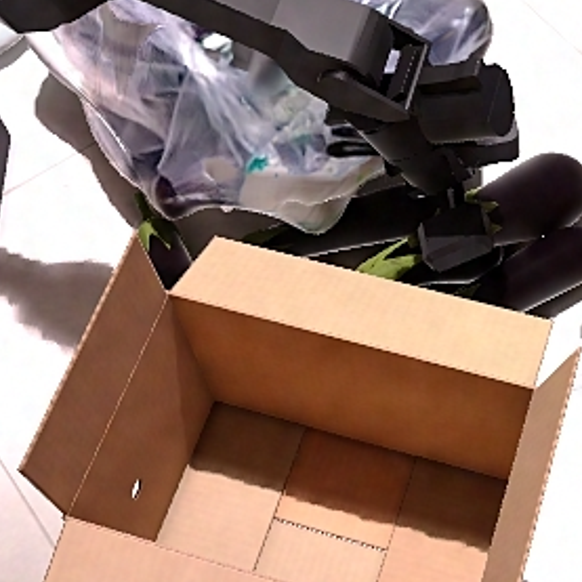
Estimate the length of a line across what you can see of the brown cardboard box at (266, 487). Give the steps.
Actual size: about 32.3 cm
Endpoints: (37, 427), (529, 556)
Size in pixels = sqrt((529 - 37)^2 + (556 - 427)^2) = 509 px
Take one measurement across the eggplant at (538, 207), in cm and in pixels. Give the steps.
Actual size: about 7.7 cm
Endpoints: (515, 165), (552, 232)
Size in pixels = sqrt((552 - 515)^2 + (232 - 165)^2) = 77 px
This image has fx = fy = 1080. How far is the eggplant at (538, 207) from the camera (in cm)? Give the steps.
Distance = focal length * actual size / size in pixels = 1080 * 7.7 / 77 = 108.0 cm
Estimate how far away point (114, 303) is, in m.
0.734
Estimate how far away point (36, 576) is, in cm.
102.2
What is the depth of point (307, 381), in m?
0.888
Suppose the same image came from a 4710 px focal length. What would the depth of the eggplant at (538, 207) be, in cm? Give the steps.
Distance = focal length * actual size / size in pixels = 4710 * 7.7 / 77 = 471.0 cm
